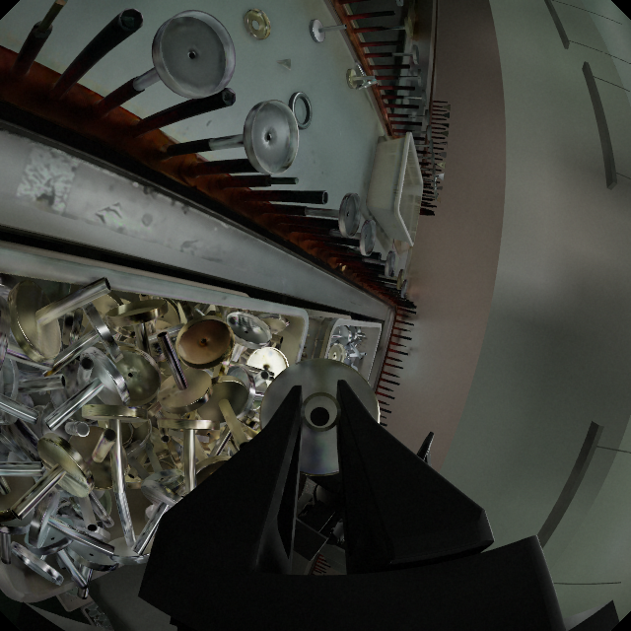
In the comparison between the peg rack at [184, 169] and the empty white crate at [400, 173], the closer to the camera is the peg rack.
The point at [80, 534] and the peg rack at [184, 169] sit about 40.8 centimeters from each other.
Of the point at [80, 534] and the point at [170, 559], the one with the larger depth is the point at [80, 534].
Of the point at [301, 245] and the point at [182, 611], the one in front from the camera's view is the point at [182, 611].
